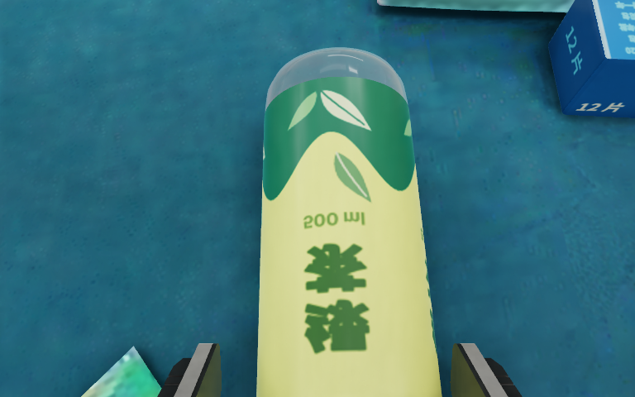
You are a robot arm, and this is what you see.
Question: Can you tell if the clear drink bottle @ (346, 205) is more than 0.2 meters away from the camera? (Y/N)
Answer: N

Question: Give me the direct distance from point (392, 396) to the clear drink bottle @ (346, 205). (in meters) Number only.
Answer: 0.063

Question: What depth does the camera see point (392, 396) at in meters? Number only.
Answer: 0.140

